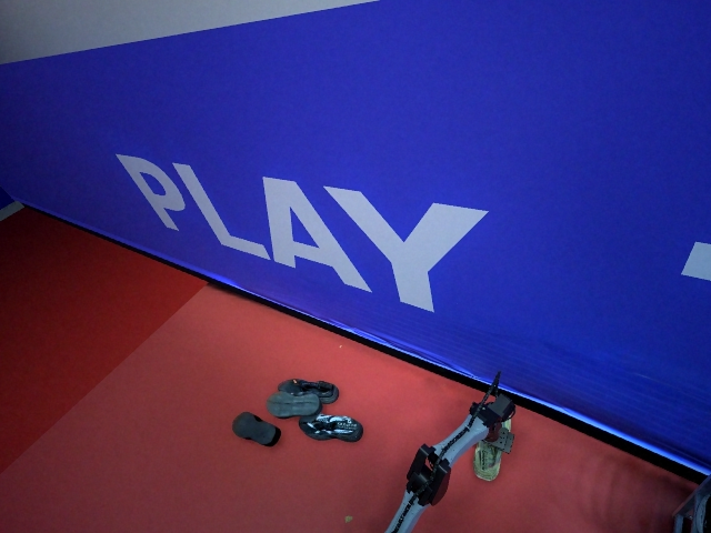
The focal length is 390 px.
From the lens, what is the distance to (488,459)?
4.150 feet

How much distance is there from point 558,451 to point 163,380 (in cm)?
171.6

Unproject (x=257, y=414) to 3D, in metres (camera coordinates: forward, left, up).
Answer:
(1.636, 0.413, -0.624)

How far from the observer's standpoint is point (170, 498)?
1.464m

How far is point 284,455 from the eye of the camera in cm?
147.8

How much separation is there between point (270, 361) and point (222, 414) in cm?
30.0

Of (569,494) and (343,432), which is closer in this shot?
(569,494)

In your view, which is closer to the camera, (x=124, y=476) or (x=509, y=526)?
(x=509, y=526)

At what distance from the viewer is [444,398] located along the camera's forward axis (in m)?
1.494

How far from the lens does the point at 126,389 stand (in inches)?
75.32

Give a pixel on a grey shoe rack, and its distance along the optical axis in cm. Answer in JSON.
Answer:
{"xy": [682, 511], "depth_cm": 103.6}

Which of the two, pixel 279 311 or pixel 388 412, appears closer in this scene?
pixel 388 412

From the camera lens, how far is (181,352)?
2.006 meters

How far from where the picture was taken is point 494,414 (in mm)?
1110

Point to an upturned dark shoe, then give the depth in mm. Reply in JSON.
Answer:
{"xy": [246, 430], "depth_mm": 1550}

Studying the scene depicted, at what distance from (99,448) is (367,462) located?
1.206 m

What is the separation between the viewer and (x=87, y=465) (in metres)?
1.651

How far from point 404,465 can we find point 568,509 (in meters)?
0.501

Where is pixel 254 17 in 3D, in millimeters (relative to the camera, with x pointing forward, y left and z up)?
(963, 249, 617)
